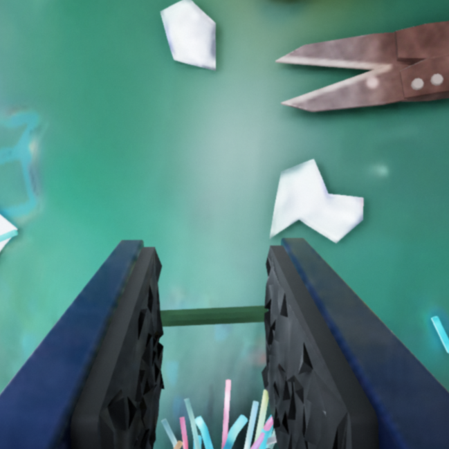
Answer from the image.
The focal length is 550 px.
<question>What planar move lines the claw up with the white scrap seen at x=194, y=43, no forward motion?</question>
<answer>0.4 cm to the left, 5.2 cm up.</answer>
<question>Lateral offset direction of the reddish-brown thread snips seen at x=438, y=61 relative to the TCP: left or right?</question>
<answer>Right.</answer>
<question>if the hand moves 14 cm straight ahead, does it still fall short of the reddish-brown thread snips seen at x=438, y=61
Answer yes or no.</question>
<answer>No.</answer>
